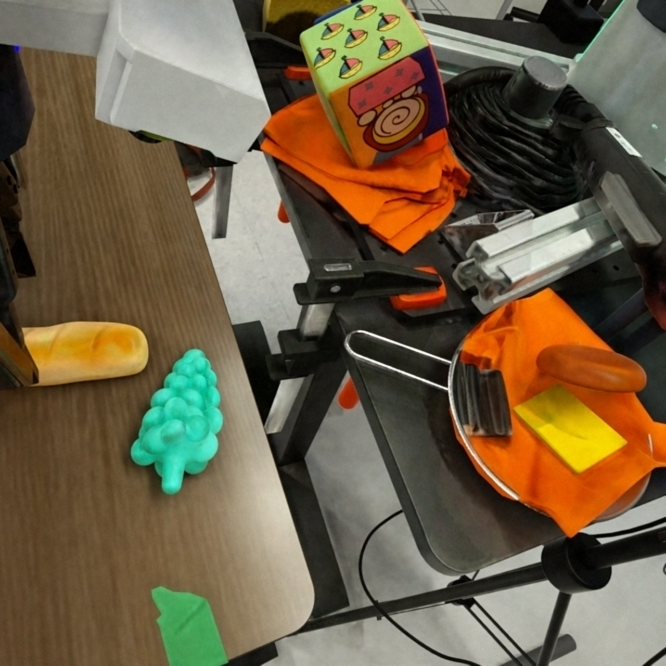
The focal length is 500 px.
From where the picture was taken, the black cylindrical handle at 606,167 is about 0.377 m away.
distance from the spot at pixel 356,254 to the coiled black cable at 463,137 is roughly 0.146 m
Straight-line distance, the small pan at 452,386 to the black cylindrical handle at 606,167: 0.216 m.
The spot at pixel 10,294 is at a depth of 0.196 m.
For the colourful cloth cube at 383,40 versus the coiled black cable at 463,137, closer to the camera is the colourful cloth cube.
